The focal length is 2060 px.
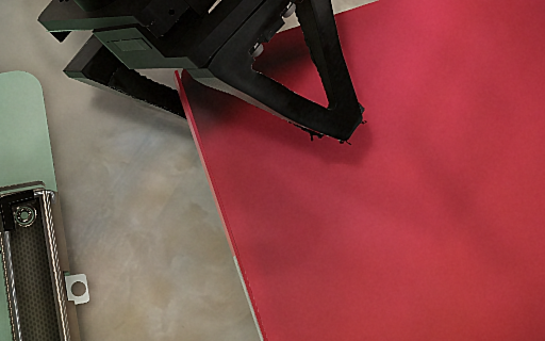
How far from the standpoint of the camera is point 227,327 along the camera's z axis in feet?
3.064

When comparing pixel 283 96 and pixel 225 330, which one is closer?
pixel 283 96

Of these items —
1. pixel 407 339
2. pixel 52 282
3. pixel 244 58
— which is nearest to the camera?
pixel 244 58

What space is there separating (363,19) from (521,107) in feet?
0.255

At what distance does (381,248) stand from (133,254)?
0.421ft

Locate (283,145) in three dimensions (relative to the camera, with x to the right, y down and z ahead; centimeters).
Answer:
(0.5, -1.1, 88.1)

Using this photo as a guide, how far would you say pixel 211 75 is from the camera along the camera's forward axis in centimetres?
77.9

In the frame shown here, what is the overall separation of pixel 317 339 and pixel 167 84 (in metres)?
0.164

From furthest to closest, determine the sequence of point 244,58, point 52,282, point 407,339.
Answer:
point 52,282, point 407,339, point 244,58

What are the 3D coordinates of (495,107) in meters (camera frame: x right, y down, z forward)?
(0.096, -0.027, 0.890)

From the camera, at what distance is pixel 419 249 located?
0.880 metres

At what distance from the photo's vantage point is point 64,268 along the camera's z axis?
93.5 centimetres

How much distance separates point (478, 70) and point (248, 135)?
0.104 meters

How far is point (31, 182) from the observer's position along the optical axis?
95.1 cm

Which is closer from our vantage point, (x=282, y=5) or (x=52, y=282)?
(x=282, y=5)

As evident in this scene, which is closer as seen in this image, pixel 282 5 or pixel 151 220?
pixel 282 5

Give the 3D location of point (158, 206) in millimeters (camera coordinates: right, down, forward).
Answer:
(-53, 16, 952)

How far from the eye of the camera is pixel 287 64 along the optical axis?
0.885 metres

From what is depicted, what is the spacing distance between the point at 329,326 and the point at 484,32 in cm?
14.4

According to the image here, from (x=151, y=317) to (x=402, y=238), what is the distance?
0.424ft

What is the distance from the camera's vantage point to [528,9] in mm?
896

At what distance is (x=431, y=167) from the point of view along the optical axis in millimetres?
885

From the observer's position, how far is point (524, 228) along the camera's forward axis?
88.5cm
